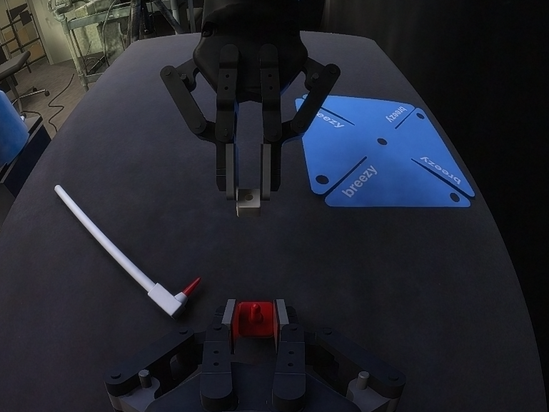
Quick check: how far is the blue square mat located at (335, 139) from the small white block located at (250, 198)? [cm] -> approximately 18.3 centimetres
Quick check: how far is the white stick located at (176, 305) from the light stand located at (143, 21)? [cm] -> approximately 85.0 centimetres
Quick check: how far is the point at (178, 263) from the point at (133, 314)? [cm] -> approximately 5.9 centimetres
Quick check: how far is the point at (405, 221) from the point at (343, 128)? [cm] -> approximately 15.0 centimetres
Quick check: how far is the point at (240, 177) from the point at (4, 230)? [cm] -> approximately 30.2 centimetres
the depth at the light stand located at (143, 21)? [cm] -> approximately 67.9 centimetres
